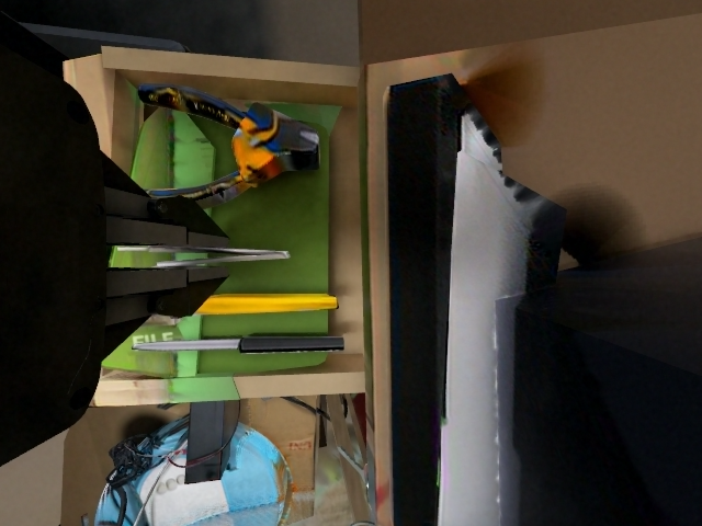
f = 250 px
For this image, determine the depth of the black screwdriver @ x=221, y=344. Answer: Looks like 17.4 cm.
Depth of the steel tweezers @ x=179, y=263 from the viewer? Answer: I'd say 15.0 cm.
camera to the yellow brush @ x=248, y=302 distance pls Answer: Its depth is about 16.6 cm.
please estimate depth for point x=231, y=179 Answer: Somewhere near 15.7 cm.
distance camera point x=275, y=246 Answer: That's 18.3 cm.
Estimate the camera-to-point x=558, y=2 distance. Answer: 13.7 cm, roughly.
